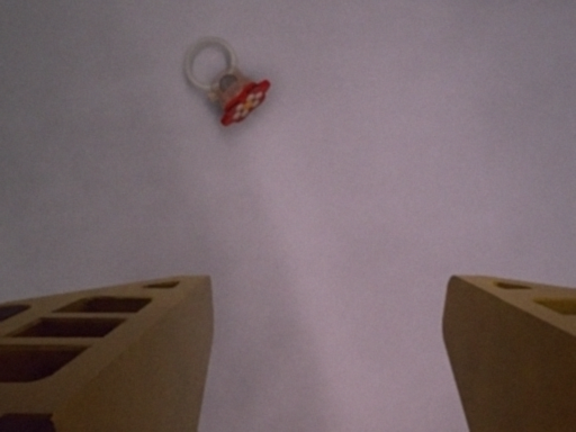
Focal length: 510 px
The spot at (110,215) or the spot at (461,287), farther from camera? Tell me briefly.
Probably the spot at (110,215).
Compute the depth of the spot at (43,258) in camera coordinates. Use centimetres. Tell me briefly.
Close to 21.9 cm.
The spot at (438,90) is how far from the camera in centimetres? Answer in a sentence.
The spot at (438,90) sits about 20.8 cm away.
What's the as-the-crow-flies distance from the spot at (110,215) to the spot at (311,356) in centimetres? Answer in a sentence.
It's about 10.5 cm.
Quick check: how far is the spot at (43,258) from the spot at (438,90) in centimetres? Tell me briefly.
approx 18.0 cm
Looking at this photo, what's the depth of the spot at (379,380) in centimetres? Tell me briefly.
22.4 cm, roughly.
